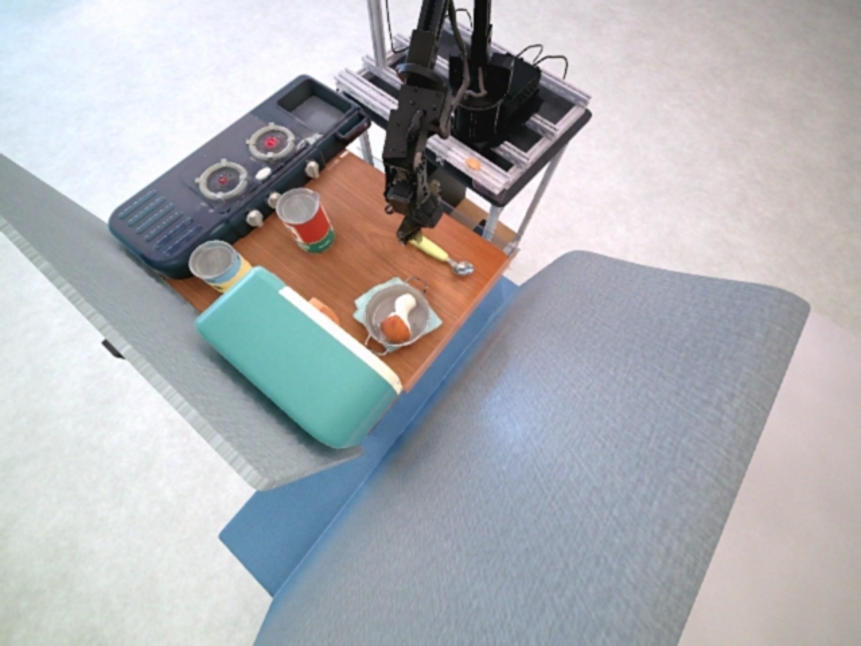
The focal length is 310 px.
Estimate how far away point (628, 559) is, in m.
0.272
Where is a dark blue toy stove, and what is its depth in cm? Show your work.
Position in the image: (241, 167)
Endpoints: (136, 255), (348, 98)
Span in the image = √((348 − 136)² + (255 − 98)²) = 264 px
True span ≈ 47.0 cm
Distance = focal length × true span ÷ span in the image = 310 × 47.0 ÷ 264 = 55.2 cm
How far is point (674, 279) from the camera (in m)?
0.425
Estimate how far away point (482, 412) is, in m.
0.431
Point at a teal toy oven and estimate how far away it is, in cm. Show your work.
Position in the image: (332, 380)
Endpoints: (228, 289), (375, 422)
Span in the image = √((375 − 228)² + (422 − 289)²) = 198 px
True span ≈ 22.3 cm
Distance = focal length × true span ÷ span in the image = 310 × 22.3 ÷ 198 = 34.9 cm
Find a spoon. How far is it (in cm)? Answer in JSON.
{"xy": [467, 268], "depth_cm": 52.6}
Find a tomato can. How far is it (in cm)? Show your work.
Position in the image: (303, 224)
Endpoints: (289, 232), (324, 208)
Span in the image = √((324 − 289)² + (232 − 208)²) = 42 px
True span ≈ 6.6 cm
Distance = focal length × true span ÷ span in the image = 310 × 6.6 ÷ 42 = 48.7 cm
